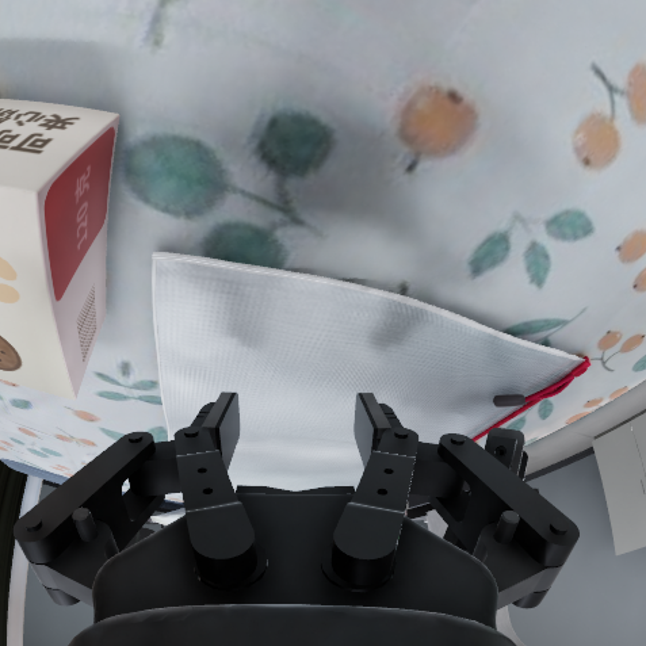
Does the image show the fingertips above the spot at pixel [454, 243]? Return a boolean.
false
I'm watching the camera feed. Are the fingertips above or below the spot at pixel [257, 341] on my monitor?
below
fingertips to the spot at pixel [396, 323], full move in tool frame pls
right: 4.4 cm, up: 4.0 cm, forward: 0.9 cm
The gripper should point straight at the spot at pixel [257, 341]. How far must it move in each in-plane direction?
left: 1.8 cm, up: 2.8 cm
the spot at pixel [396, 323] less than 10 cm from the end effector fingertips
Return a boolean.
true
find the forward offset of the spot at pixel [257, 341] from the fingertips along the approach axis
2.0 cm
